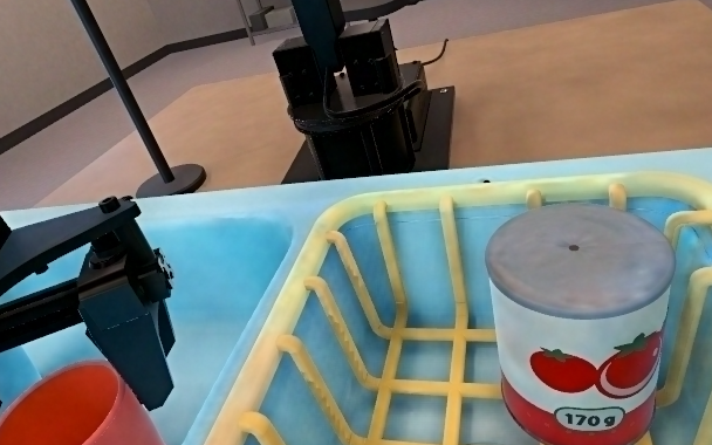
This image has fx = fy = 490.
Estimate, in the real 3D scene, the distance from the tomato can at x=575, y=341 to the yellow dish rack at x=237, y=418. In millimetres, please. 84 mm
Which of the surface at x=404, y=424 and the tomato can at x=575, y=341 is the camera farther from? The surface at x=404, y=424
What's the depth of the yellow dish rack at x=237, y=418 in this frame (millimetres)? 120 mm
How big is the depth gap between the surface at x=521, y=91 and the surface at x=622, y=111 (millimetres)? 88 mm
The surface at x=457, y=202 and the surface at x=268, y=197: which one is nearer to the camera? The surface at x=457, y=202
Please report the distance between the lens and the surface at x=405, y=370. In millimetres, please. 193 mm
